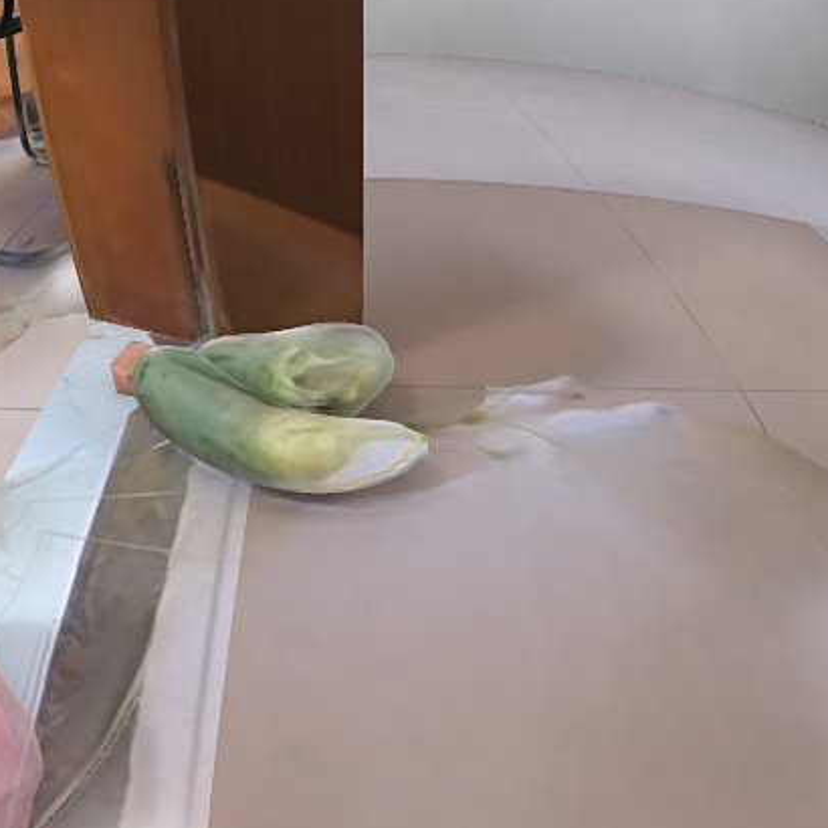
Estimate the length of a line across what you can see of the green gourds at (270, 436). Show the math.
Real size ~ 7.4 cm
Endpoints: (254, 483), (282, 404)
Size in the image = sqrt((282 - 254)**2 + (483 - 404)**2) = 84 px
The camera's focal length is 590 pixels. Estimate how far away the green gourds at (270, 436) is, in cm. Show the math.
Distance = focal length * real size / size in the image = 590 * 7.4 / 84 = 52.0 cm
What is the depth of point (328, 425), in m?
0.494
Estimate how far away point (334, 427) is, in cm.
49.1
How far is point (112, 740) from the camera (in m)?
0.351
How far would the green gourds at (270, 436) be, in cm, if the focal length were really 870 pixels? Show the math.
Distance = focal length * real size / size in the image = 870 * 7.4 / 84 = 76.6 cm
